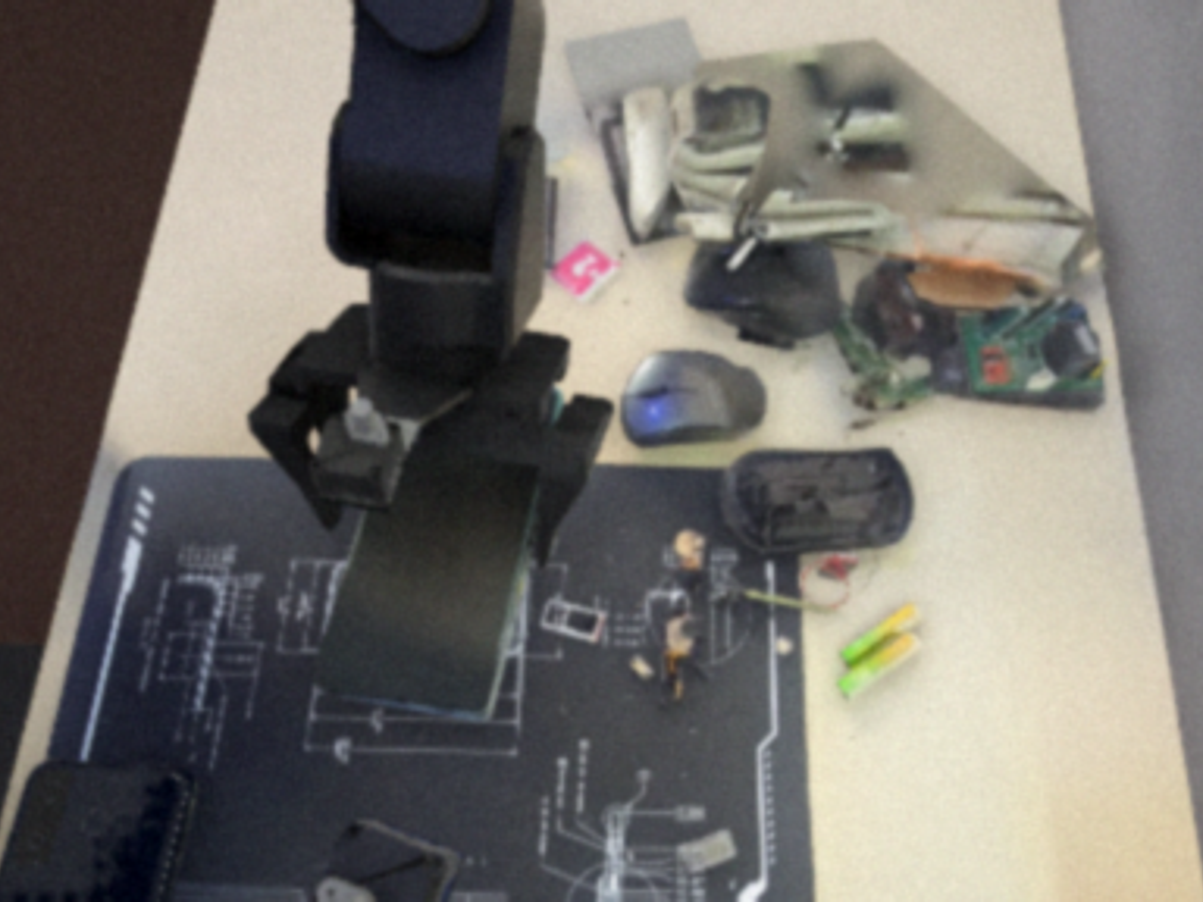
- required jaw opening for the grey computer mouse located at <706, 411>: 5 cm.
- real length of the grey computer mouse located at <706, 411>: 8 cm.
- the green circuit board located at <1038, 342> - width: 6 cm.
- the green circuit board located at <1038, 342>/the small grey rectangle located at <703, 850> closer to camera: The small grey rectangle.
